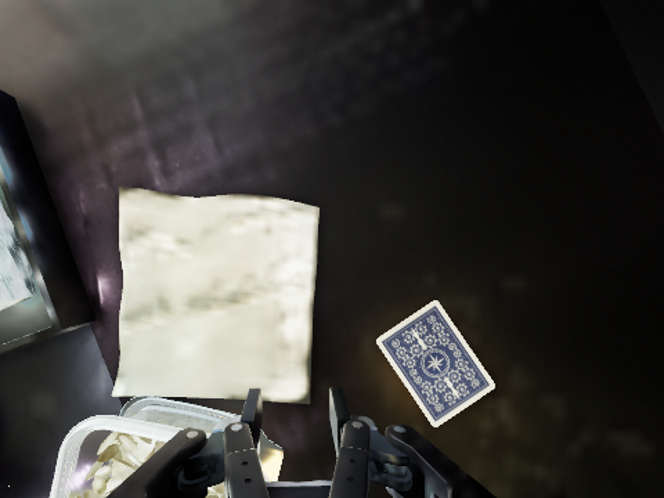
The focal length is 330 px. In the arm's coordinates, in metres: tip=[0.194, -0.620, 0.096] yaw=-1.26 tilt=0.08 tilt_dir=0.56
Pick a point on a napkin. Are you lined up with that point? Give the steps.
Napkin: at (245, 291)
Spot straight below the gripper: (296, 360)
Offset right in the image ≈ -0.044 m
Offset up in the image ≈ 0.058 m
Image right, in the arm's axes = (cos(yaw), sin(yaw)) = (cos(-1.26), sin(-1.26)) = (0.306, -0.952)
Image up, in the arm's axes = (-sin(yaw), cos(yaw)) = (0.952, 0.306)
Move = offset right × image right + offset up × image up = -0.044 × (0.306, -0.952) + 0.058 × (0.952, 0.306) = (0.042, 0.060) m
Goal = tip + move = (0.194, -0.620) + (0.042, 0.060) = (0.236, -0.560) m
Distance to move = √(0.042² + 0.060²) = 0.073 m
Lined up (within 0.02 m)? 0.073 ≥ 0.02, so no
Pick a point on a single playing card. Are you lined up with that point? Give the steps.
Single playing card: at (446, 381)
Spot straight below the gripper: (296, 360)
Offset right in the image ≈ 0.125 m
Offset up in the image ≈ -0.017 m
Image right, in the arm's axes = (cos(yaw), sin(yaw)) = (cos(-1.26), sin(-1.26)) = (0.306, -0.952)
Image up, in the arm's axes = (-sin(yaw), cos(yaw)) = (0.952, 0.306)
Move = offset right × image right + offset up × image up = 0.125 × (0.306, -0.952) + (-0.017) × (0.952, 0.306) = (0.022, -0.124) m
Goal = tip + move = (0.194, -0.620) + (0.022, -0.124) = (0.216, -0.744) m
Distance to move = √(0.022² + (-0.124)²) = 0.126 m
Lined up (within 0.02 m)? 0.126 ≥ 0.02, so no
